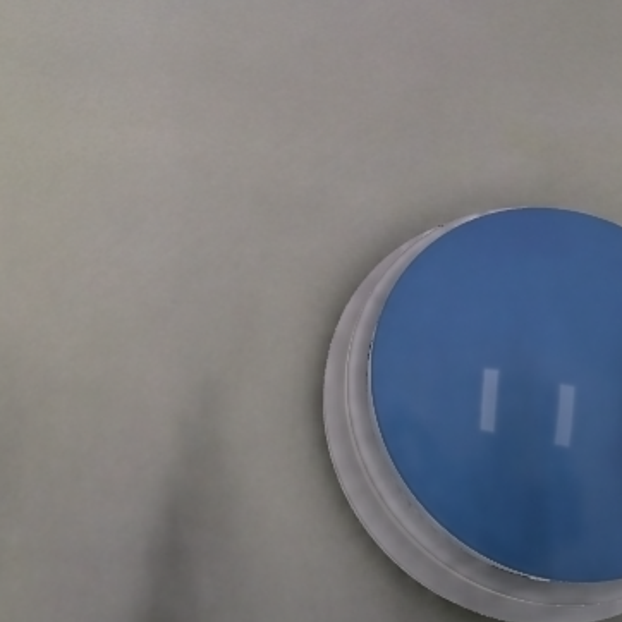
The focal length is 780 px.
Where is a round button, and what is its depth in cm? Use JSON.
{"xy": [562, 310], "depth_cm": 14.4}
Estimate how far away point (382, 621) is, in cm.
16.4
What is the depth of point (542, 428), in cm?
13.6
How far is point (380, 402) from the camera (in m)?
0.147
